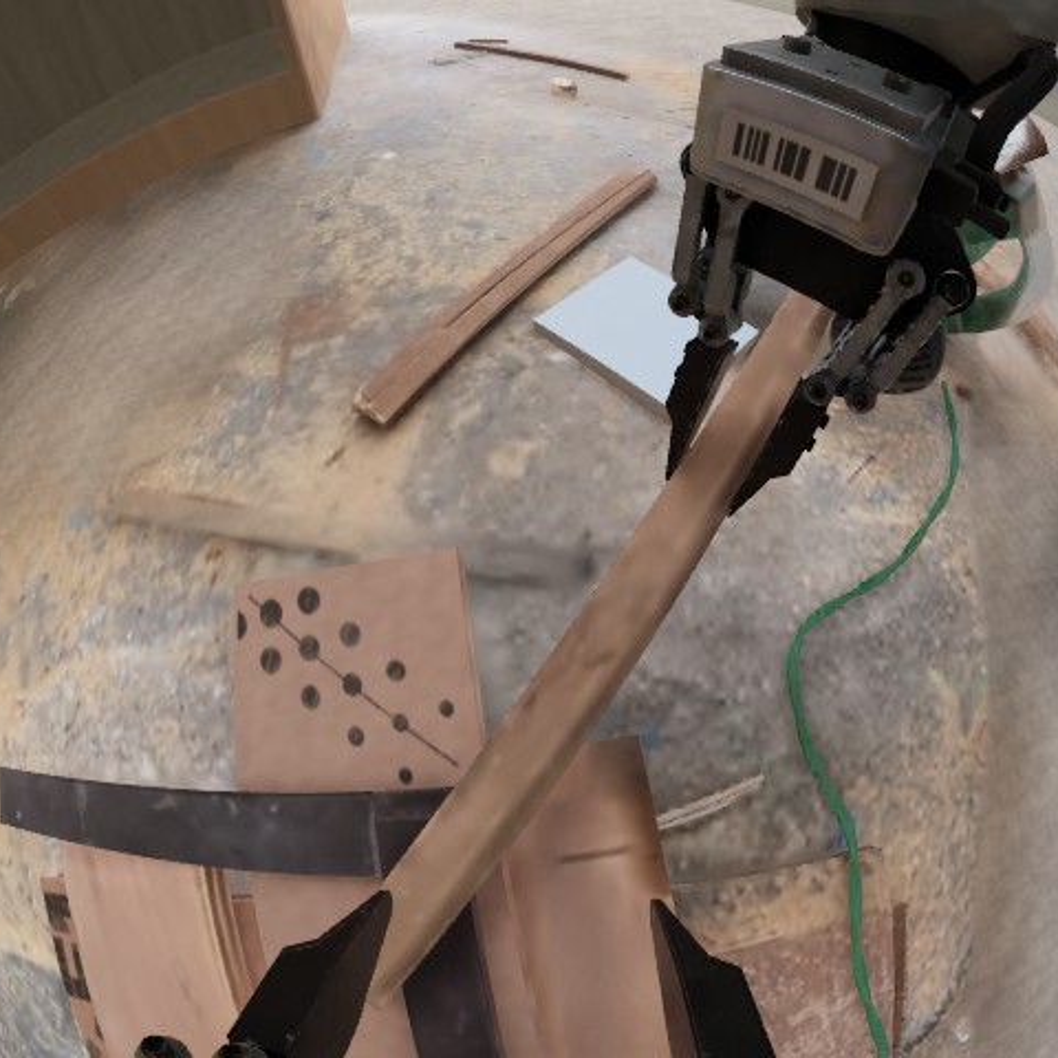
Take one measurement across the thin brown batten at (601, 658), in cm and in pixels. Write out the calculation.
Physical size ≈ 2.5 cm
Edge pixels: (564, 633), (628, 676)
Apparent size = sqrt((628 - 564)^2 + (676 - 633)^2) = 77 px
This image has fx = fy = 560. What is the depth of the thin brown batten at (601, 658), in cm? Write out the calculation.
Depth = focal length * physical size / apparent size = 560 * 2.5 / 77 = 18.2 cm
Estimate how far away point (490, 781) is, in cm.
16.1
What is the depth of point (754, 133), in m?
0.074
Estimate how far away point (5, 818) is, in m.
0.177
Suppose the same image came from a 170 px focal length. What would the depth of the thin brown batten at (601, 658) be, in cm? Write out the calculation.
Depth = focal length * physical size / apparent size = 170 * 2.5 / 77 = 5.5 cm
